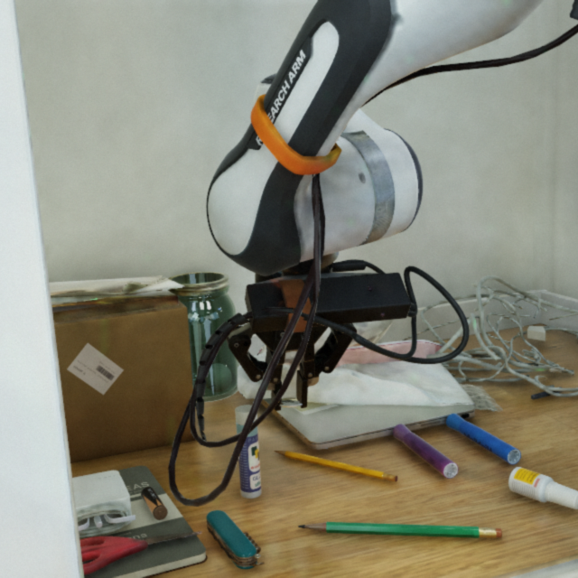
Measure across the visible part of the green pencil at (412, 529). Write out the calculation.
Real size ≈ 18.3 cm
Endpoints: (298, 526), (502, 533)
Size in pixels = √((502 - 298)² + (533 - 526)²) = 204 px
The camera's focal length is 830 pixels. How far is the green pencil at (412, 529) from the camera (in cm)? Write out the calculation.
Depth = focal length × real size / size in pixels = 830 × 18.3 / 204 = 74.5 cm
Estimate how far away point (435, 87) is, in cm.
127.7
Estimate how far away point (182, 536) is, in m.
0.761
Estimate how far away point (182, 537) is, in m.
0.761
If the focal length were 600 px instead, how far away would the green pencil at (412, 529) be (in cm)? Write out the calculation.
Depth = focal length × real size / size in pixels = 600 × 18.3 / 204 = 53.8 cm
